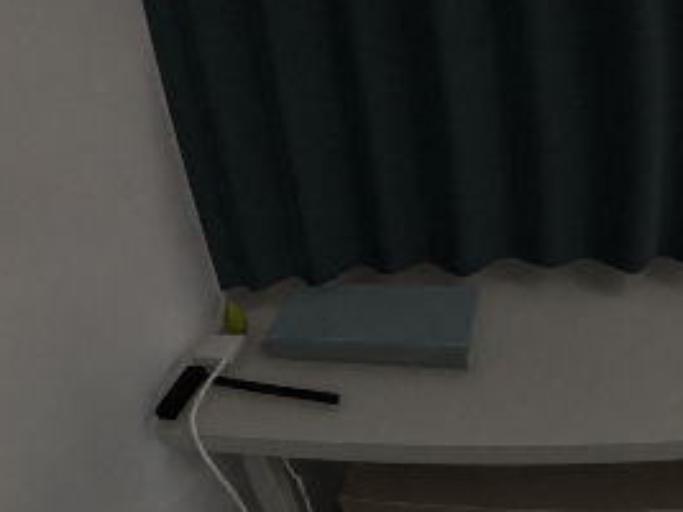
> Could you estimate how far the grey flat box at pixel (454, 328) is from the camera in mm?
457 millimetres
> What depth would a depth sensor at the camera report for the black power adapter at pixel (180, 398) in mm?
460 millimetres
> What depth would a depth sensor at the camera report for point (494, 428) in mm?
375 millimetres
> Which is the more distant of point (216, 65) and point (39, 98)?
Point (216, 65)
> What's the straight distance from the black power adapter at pixel (180, 398) over to the grey flat box at pixel (454, 328) in mm?
269 millimetres
> Depth reading at point (331, 101) in mm?
521 millimetres
> In terms of depth, which comes first from the camera: point (54, 323) or point (666, 206)?
Point (54, 323)
> What's the range from the camera to point (484, 136) in mm?
497 millimetres
